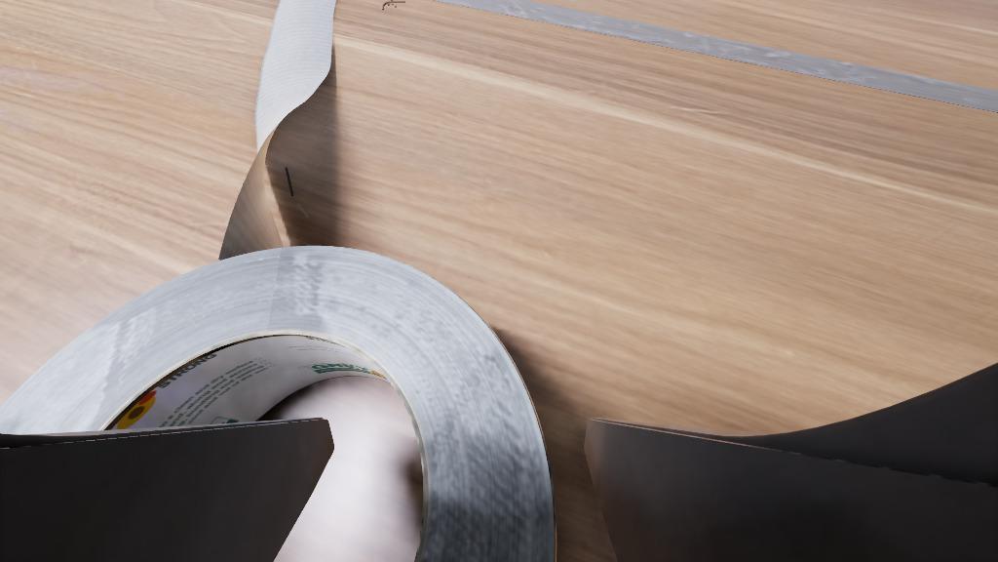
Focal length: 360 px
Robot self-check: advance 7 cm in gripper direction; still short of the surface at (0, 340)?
Nope.
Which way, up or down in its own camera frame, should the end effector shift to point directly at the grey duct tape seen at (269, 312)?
Up.
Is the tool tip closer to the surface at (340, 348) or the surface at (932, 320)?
The surface at (340, 348).
